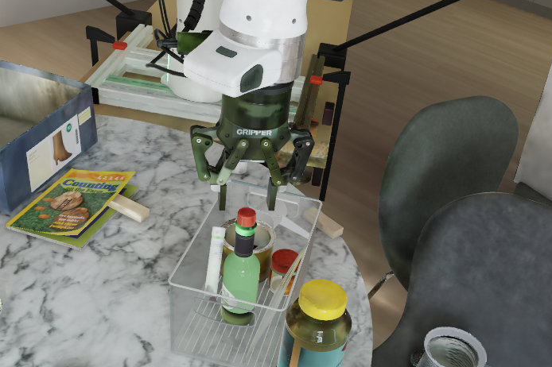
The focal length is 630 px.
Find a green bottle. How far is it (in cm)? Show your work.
Location: (246, 289)
Endpoints: (225, 260), (259, 262)
Size in the image = √((259 − 225)² + (262 − 260)²) = 34 px
Real size ≈ 4.5 cm
Depth = focal length × real size / size in the image = 630 × 4.5 / 34 = 83.4 cm
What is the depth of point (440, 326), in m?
1.316
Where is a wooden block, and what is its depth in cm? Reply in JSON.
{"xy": [332, 228], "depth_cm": 107.8}
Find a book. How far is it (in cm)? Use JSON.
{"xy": [75, 222], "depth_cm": 98.4}
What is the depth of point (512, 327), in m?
1.262
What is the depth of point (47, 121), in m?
1.033
